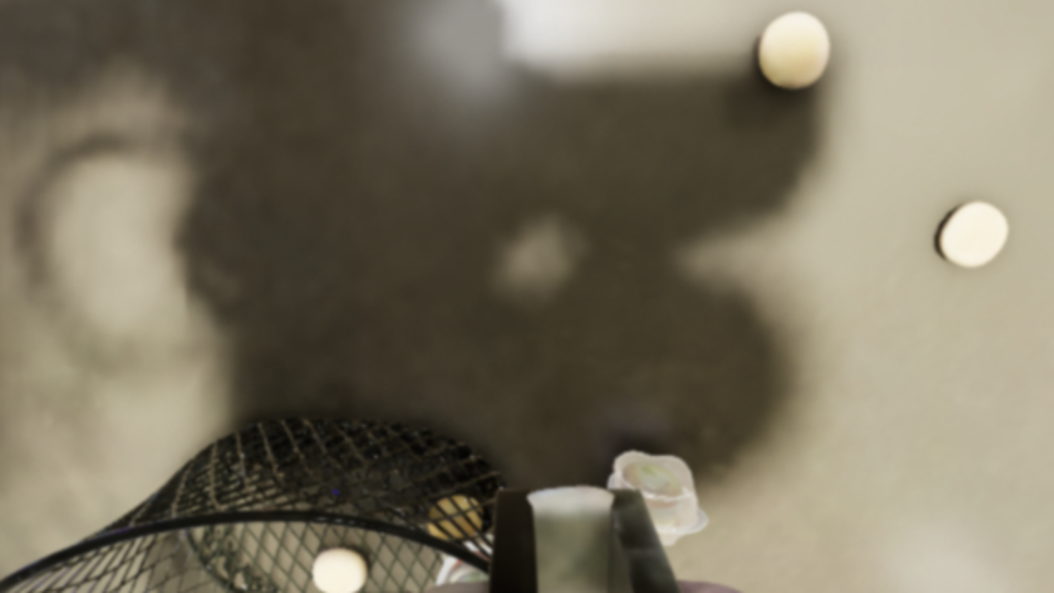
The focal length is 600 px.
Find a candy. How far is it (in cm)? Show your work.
Position in the image: (789, 39)
Edge pixels: (794, 12), (794, 87)
Size in the image = 87 - 12 = 75 px
Physical size: about 2.4 cm
Distance from the camera = focal length * physical size / size in the image = 600 * 2.4 / 75 = 19.2 cm
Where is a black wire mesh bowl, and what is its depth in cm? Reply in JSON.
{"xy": [229, 515], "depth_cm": 14.1}
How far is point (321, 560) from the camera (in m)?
0.262
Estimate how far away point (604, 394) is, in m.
0.248
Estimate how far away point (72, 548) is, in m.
0.142
